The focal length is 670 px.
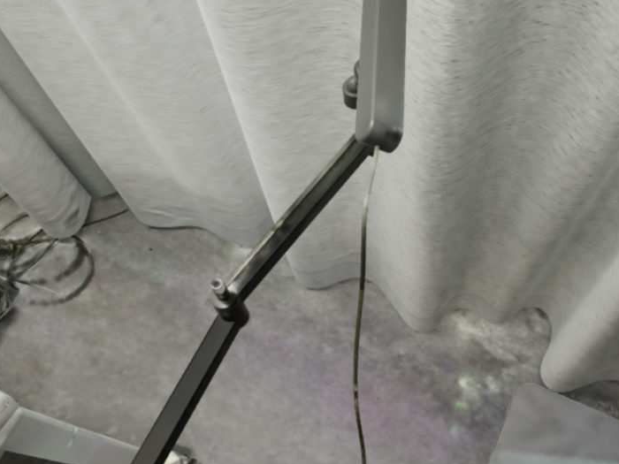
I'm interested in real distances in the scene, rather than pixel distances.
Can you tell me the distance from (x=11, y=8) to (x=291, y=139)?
547 millimetres

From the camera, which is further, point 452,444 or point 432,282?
point 452,444

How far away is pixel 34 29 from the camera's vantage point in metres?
1.251

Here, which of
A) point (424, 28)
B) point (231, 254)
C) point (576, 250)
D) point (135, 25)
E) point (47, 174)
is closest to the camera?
point (424, 28)

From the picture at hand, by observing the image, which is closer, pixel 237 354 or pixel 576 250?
pixel 576 250

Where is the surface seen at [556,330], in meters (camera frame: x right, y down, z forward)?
(0.597, 0.239, 1.575)

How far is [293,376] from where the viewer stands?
66.93 inches

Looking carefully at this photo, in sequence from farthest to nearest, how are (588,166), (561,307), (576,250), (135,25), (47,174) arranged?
(47,174), (561,307), (576,250), (135,25), (588,166)

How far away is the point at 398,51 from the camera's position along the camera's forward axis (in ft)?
1.917

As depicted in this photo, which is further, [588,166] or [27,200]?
[27,200]

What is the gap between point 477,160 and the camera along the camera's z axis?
101.1 cm

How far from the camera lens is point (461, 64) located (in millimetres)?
770

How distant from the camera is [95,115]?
4.830 ft

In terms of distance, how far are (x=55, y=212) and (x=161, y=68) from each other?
797 mm

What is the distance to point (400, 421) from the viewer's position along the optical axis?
1.617 m

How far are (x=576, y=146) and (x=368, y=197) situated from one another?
1.538ft

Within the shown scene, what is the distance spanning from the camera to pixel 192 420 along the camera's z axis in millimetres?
1686

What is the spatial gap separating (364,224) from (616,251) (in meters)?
0.768

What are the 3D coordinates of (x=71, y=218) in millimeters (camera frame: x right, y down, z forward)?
(-657, -36, 1881)

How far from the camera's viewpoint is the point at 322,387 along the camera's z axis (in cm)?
167.8

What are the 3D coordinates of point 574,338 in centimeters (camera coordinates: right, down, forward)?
(51.5, 20.8, 126.6)

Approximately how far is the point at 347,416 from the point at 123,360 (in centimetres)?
60.9

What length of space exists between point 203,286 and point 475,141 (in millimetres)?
1074
